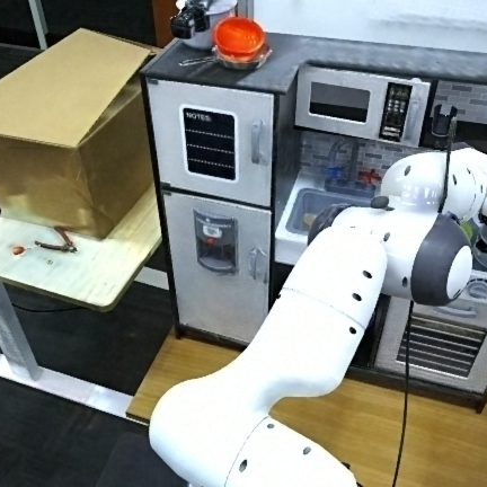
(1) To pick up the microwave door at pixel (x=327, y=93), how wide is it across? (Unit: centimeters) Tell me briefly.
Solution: Looks like 15 cm.
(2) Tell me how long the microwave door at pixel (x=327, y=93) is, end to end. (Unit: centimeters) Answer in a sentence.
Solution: I'd say 28 cm.
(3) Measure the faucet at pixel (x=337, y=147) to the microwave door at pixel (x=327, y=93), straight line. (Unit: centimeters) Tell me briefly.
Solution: Best guess: 14 cm.
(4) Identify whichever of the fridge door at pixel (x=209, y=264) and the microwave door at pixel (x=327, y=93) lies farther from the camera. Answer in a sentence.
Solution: The fridge door is deeper.
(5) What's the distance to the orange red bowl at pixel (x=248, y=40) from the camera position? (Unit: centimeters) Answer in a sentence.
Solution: The orange red bowl at pixel (x=248, y=40) sits about 122 cm away.
